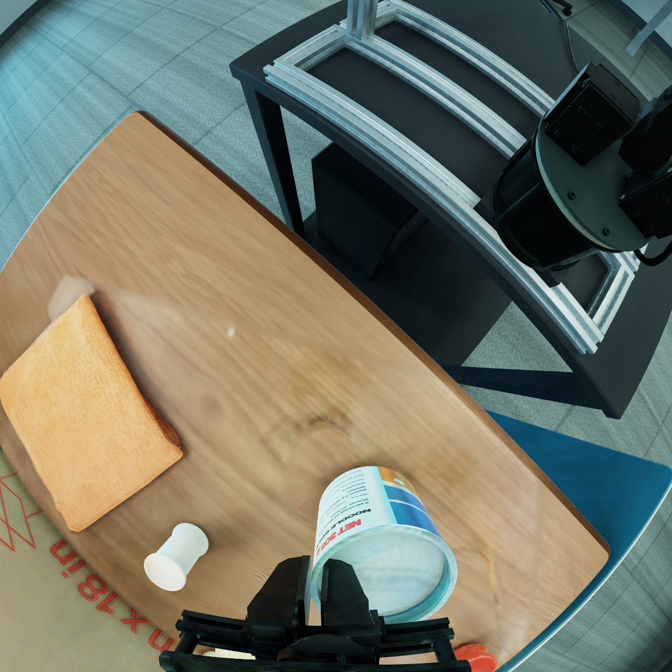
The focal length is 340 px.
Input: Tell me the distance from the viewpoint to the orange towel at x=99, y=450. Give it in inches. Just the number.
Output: 8.0
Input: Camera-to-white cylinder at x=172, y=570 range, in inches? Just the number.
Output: 6.3
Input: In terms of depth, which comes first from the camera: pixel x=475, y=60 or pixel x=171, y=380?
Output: pixel x=171, y=380
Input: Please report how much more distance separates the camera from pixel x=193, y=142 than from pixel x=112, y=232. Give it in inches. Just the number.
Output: 28.8
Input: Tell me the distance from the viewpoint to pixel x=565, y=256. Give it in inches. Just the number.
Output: 7.1
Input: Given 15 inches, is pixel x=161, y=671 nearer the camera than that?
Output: Yes
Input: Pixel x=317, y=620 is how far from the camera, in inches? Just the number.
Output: 8.1
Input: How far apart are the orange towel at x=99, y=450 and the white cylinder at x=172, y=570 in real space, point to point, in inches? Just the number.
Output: 4.1
